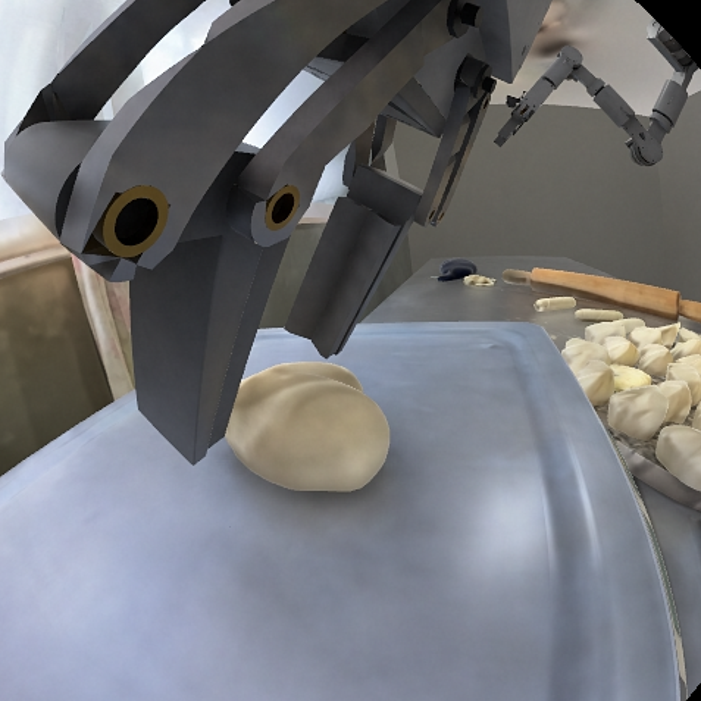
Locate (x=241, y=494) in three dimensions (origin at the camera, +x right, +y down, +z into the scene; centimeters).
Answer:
(-3.0, 4.0, 8.7)

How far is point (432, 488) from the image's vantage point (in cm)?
8.3

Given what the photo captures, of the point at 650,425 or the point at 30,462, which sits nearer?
the point at 30,462

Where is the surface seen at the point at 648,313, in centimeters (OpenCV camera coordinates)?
(64.6, -9.2, 54.5)

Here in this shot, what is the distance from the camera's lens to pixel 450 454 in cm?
9.5

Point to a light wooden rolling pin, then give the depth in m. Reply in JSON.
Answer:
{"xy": [654, 304], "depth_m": 0.518}

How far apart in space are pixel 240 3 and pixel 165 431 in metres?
0.082

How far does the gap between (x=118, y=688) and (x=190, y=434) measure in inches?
2.27

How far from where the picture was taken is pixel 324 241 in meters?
0.112

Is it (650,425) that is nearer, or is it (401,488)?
(401,488)

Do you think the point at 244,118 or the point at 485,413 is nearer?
the point at 244,118

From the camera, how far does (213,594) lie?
0.179 ft

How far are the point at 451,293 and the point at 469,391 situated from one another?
79.8 cm

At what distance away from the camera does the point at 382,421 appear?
0.091 meters

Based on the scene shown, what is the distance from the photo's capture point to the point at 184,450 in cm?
7.1

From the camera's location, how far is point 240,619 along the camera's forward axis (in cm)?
4.9

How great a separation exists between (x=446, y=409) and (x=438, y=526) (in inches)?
2.18

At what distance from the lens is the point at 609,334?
0.351 meters
